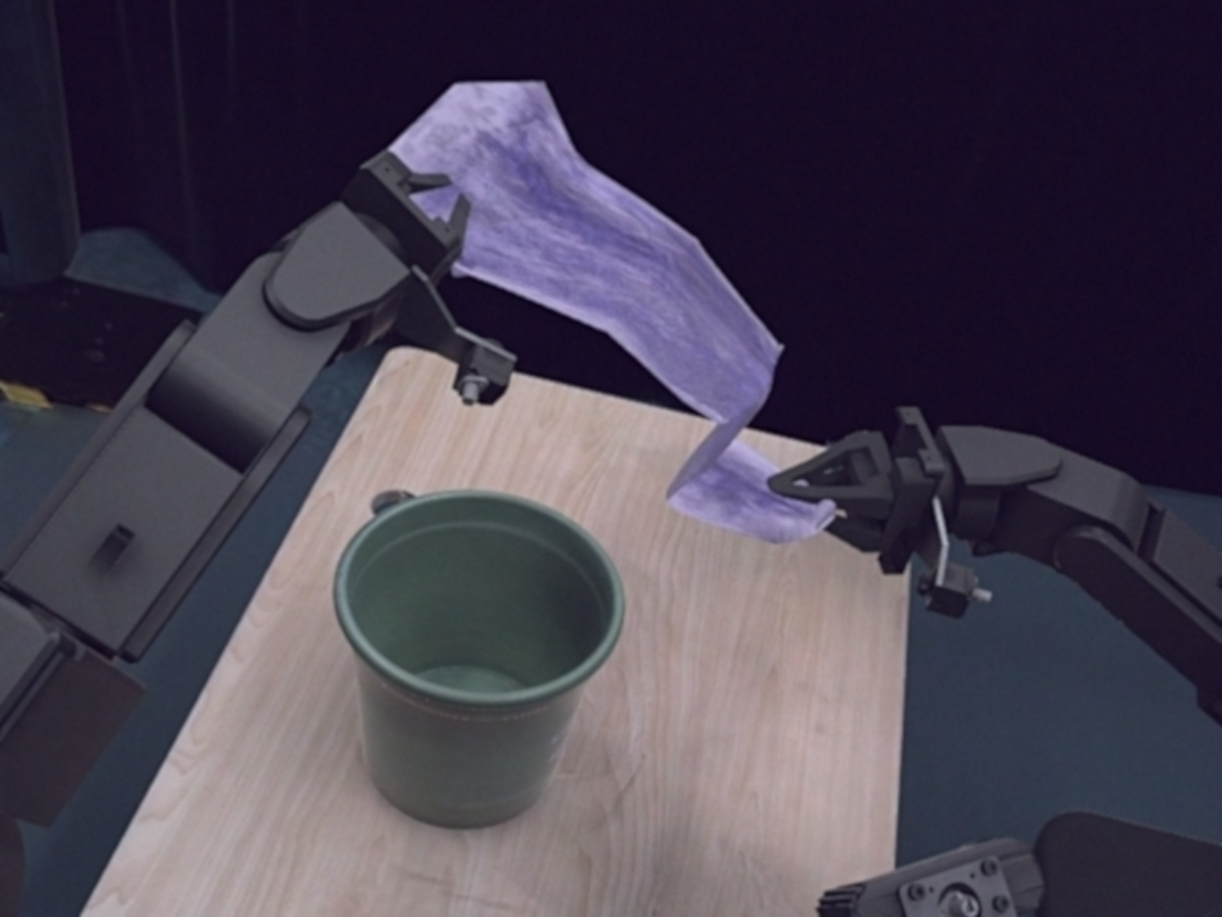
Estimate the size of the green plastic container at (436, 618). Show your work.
Physical span ~ 26.7 cm
Edges: (457, 490), (520, 815)
Span in pixels = sqrt((520 - 457)**2 + (815 - 490)**2) = 331 px
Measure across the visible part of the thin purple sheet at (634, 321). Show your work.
Physical span ~ 36.4 cm
Edges: (432, 105), (825, 525)
Span in pixels = sqrt((825 - 432)**2 + (525 - 105)**2) = 575 px
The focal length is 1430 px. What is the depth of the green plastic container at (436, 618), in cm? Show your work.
Distance = focal length * physical span / span in pixels = 1430 * 26.7 / 331 = 115.4 cm
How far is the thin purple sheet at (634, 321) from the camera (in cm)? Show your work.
Distance = focal length * physical span / span in pixels = 1430 * 36.4 / 575 = 90.5 cm
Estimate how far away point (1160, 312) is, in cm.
234.5
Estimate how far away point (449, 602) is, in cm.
122.1
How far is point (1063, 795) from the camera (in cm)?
207.7
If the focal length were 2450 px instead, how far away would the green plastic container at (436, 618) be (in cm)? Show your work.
Distance = focal length * physical span / span in pixels = 2450 * 26.7 / 331 = 197.6 cm
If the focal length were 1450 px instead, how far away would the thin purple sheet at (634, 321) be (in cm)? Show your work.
Distance = focal length * physical span / span in pixels = 1450 * 36.4 / 575 = 91.8 cm
